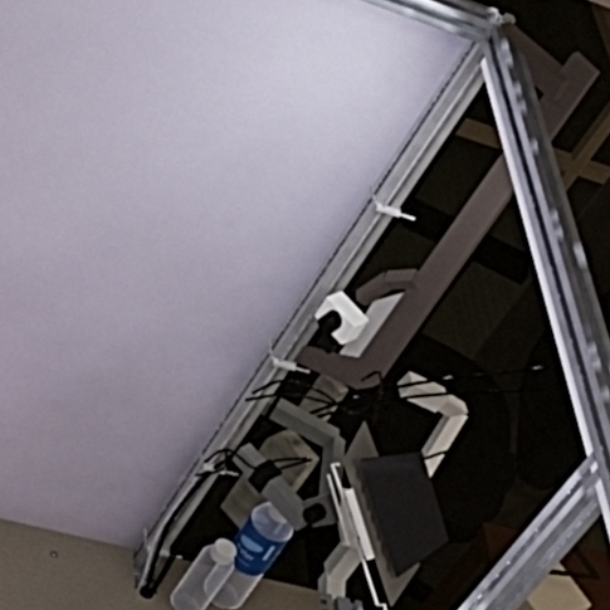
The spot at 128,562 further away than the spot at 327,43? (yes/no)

Yes

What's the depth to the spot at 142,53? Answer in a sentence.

The distance between the lens and the spot at 142,53 is 2.13 m.

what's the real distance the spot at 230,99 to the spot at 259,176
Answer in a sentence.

The spot at 230,99 and the spot at 259,176 are 0.12 m apart.

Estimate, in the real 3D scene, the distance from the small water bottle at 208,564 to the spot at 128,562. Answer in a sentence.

The straight-line distance between the small water bottle at 208,564 and the spot at 128,562 is 0.14 m.

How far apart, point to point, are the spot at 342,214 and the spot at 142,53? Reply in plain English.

Straight-line distance, the spot at 342,214 to the spot at 142,53: 0.33 m.

